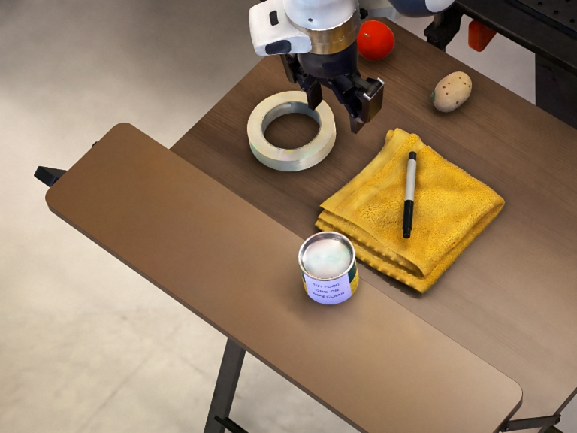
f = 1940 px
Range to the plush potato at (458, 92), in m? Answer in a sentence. The plush potato at (458, 92) is at a depth of 2.50 m.
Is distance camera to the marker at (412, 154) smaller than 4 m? Yes
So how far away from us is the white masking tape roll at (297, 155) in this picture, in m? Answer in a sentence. By my estimate, the white masking tape roll at (297, 155) is 2.48 m from the camera.
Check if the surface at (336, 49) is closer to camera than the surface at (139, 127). Yes
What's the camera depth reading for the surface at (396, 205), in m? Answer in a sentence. The surface at (396, 205) sits 2.41 m from the camera.
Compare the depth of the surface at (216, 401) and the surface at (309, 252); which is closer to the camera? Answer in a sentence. Looking at the surface at (216, 401) and the surface at (309, 252), what sits nearer the lens is the surface at (309, 252).
